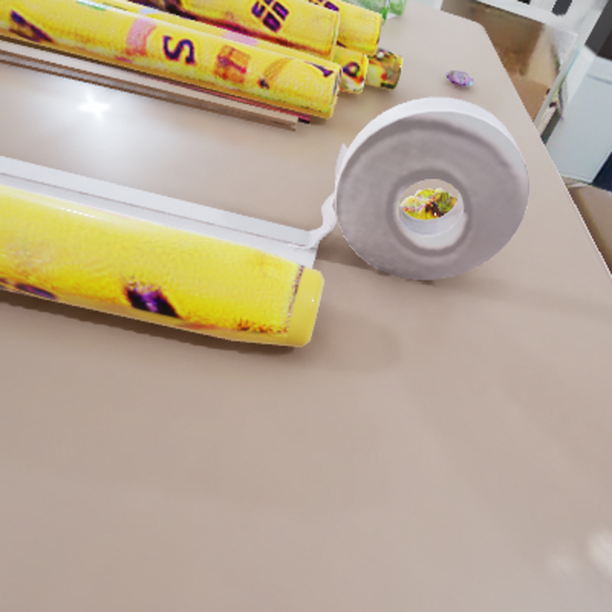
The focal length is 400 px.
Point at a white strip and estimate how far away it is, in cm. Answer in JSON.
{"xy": [211, 214], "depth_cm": 16.5}
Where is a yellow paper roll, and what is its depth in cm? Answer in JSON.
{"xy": [198, 256], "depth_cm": 11.5}
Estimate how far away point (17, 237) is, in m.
0.108
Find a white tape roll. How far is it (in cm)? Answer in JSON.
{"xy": [455, 248], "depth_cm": 16.0}
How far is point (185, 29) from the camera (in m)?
0.231
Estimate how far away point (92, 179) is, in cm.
16.2
